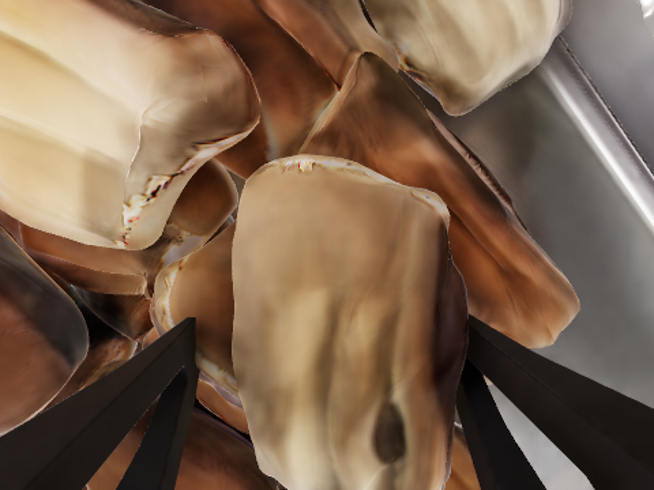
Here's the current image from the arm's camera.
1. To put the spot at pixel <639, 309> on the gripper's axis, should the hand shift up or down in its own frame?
Down.
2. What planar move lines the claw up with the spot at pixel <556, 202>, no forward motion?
131mm to the right and 2mm up.
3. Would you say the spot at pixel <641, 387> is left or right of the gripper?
Right.
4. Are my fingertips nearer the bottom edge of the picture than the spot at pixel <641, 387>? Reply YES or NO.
NO.
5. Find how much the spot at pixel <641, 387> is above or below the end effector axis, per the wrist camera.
98mm down.
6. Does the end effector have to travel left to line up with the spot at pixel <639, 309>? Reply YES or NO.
NO.
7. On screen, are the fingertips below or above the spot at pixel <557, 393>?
Above.
